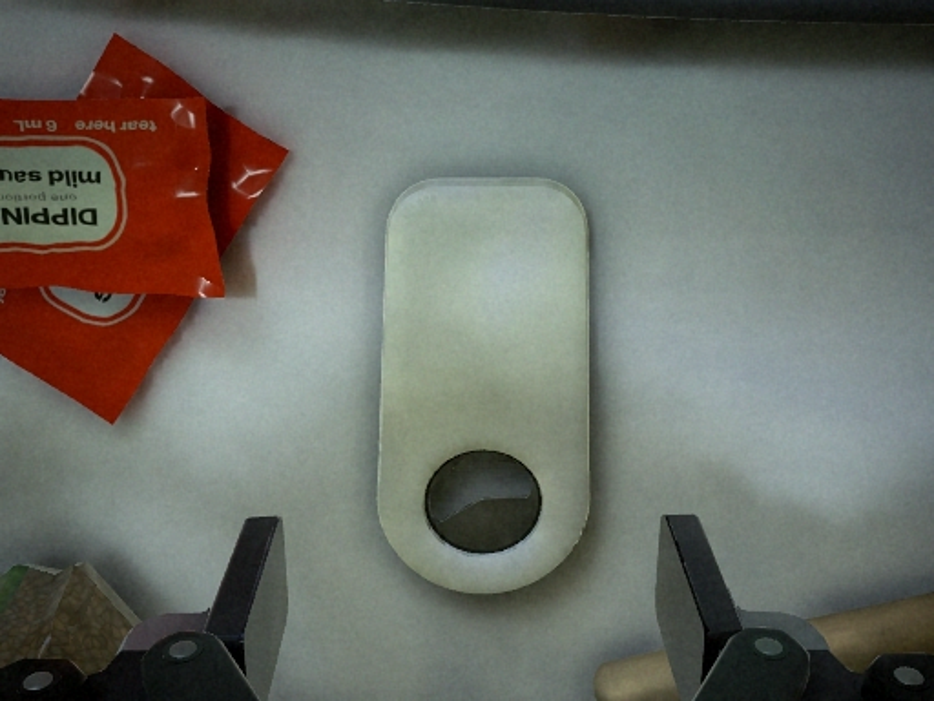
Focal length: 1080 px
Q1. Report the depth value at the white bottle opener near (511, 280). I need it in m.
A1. 0.236 meters

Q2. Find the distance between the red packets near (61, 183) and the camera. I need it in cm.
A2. 22.6 centimeters

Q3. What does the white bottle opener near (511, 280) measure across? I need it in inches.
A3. 1.9 inches

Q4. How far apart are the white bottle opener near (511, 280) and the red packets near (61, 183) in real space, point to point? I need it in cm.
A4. 9.7 centimeters

